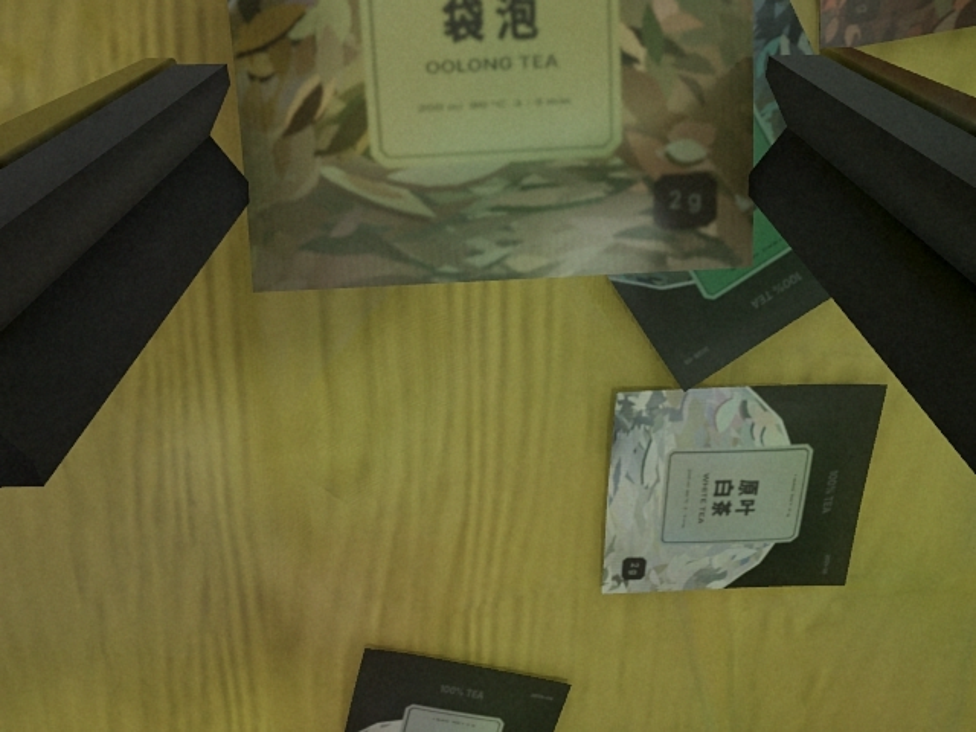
**How wide does the white tea bag at pixel (729, 470) measure? Reply in plain English.**
The white tea bag at pixel (729, 470) measures 3.4 inches across.

